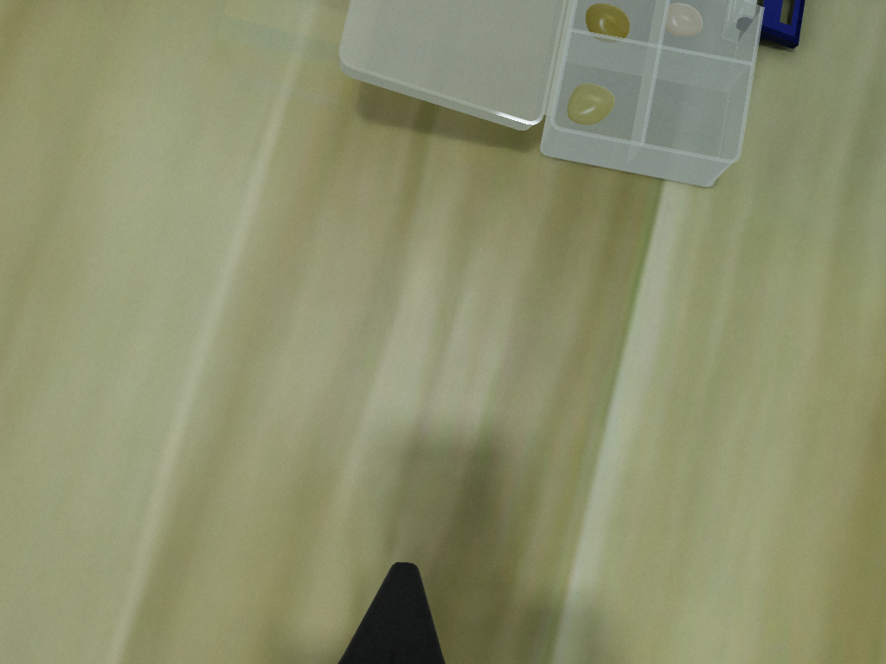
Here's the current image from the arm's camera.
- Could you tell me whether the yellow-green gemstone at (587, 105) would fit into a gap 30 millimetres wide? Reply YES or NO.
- YES
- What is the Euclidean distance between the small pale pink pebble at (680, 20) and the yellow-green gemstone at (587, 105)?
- 46 millimetres
